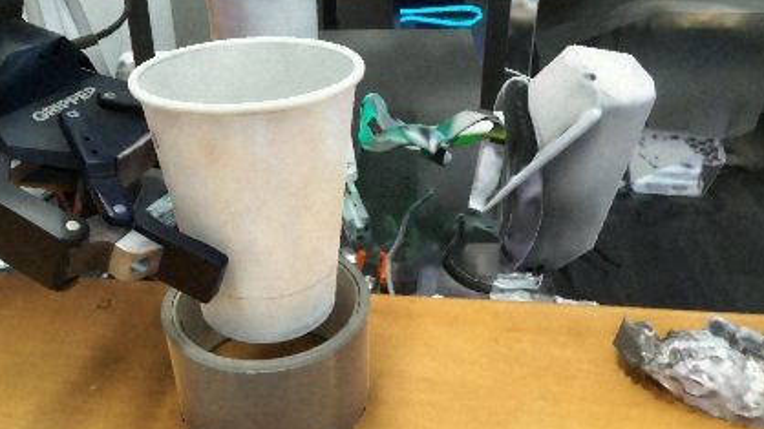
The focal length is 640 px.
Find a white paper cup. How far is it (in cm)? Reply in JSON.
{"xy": [275, 163], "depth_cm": 21.9}
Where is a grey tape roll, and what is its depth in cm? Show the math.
Pixel: (295, 409)
Endpoints: (177, 385), (368, 348)
Apparent span = sqrt((368 - 177)**2 + (385 - 348)**2) = 195 px
True span ~ 8.2 cm
Depth = focal length * true span / apparent span = 640 * 8.2 / 195 = 26.9 cm
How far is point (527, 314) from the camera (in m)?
0.344
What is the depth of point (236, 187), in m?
0.223
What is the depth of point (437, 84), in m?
1.138
